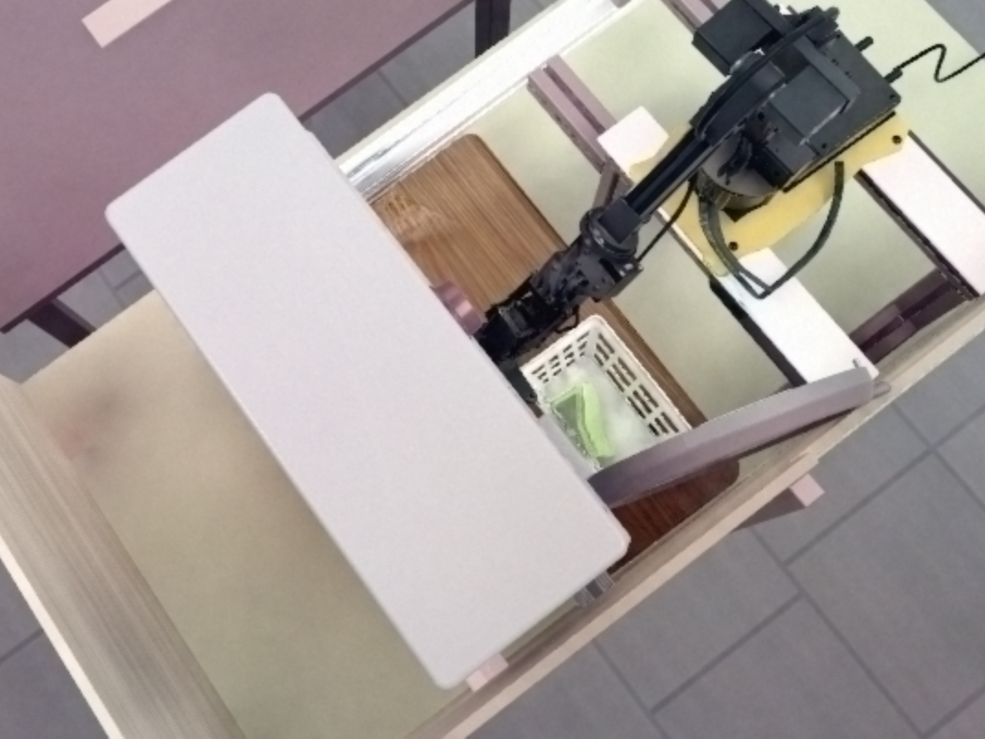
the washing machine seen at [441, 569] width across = 5.6 in
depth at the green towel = 48.2 in
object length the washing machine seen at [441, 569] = 14.8 in
